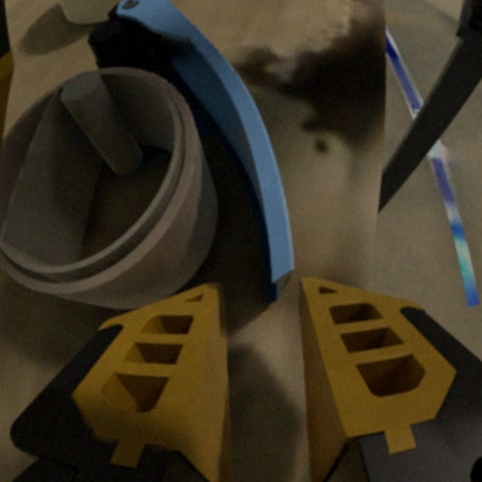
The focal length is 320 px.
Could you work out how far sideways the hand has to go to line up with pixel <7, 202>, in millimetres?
About 96 millimetres to the left.
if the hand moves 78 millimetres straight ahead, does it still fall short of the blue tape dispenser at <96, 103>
no
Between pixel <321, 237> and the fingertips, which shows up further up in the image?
Pixel <321, 237> is further up in the image.
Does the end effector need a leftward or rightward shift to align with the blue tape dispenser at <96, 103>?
Left, no doubt.
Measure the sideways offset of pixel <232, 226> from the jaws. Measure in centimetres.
It comes to 1.1 centimetres to the left.
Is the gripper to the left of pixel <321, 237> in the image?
yes
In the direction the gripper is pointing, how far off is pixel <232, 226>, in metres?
About 0.042 metres.
